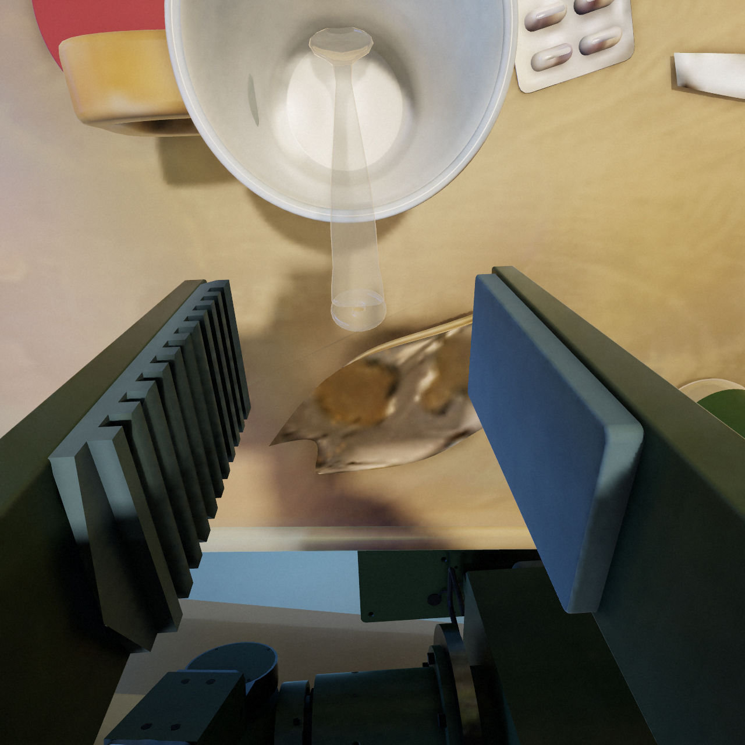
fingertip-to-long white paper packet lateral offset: Right by 0.189 m
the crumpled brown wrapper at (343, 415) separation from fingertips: 0.183 m
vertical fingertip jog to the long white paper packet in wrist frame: Up by 0.057 m
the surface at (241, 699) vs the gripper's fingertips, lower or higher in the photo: Lower
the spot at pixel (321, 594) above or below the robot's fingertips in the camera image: Below
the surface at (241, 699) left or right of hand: Left
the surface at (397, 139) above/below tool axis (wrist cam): Up by 0.025 m
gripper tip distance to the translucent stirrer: 0.039 m
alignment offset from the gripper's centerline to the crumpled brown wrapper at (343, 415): Left by 0.005 m, down by 0.109 m
